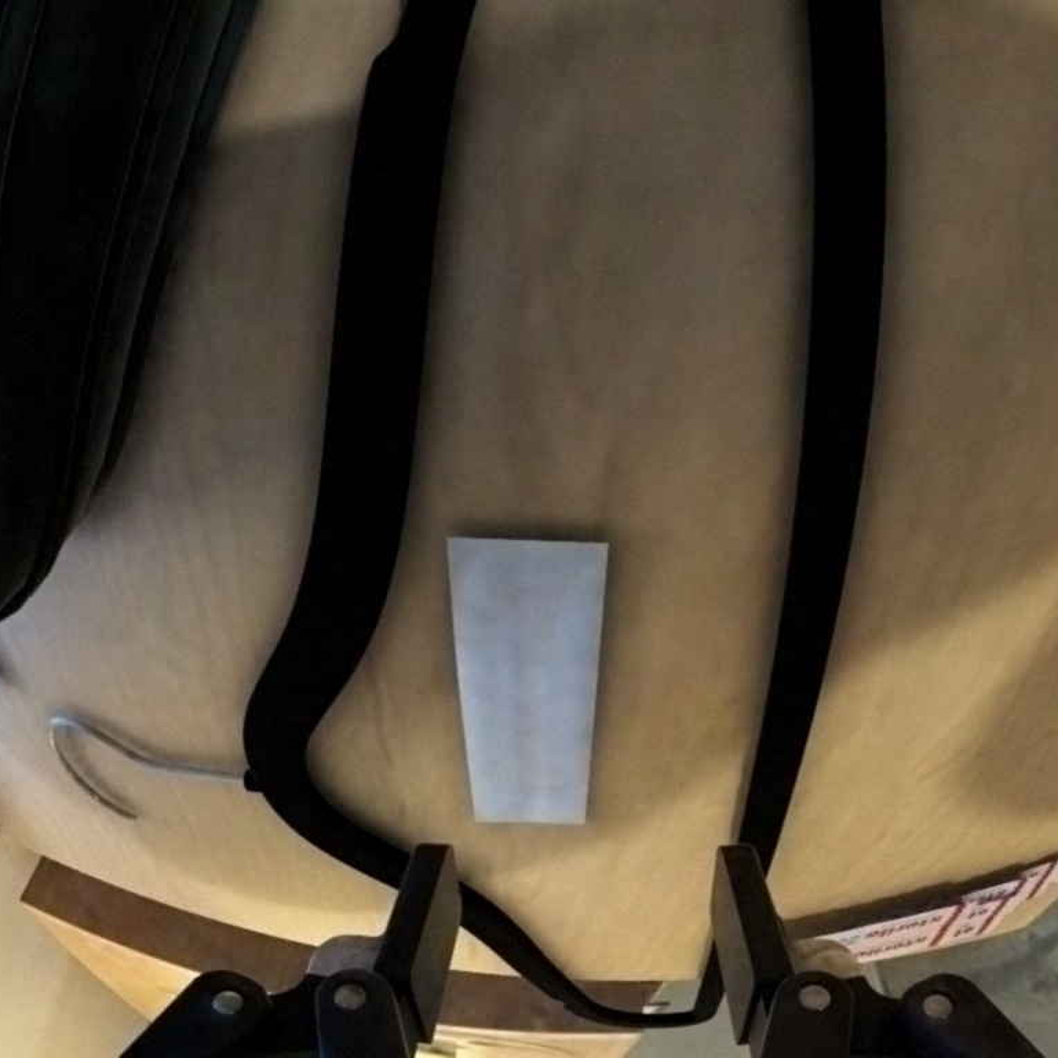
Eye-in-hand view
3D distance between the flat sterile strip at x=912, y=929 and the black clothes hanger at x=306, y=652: 24.4cm
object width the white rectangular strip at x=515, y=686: 3.0cm
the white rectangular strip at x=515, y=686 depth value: 13.3cm
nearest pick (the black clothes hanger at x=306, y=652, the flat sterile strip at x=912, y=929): The black clothes hanger
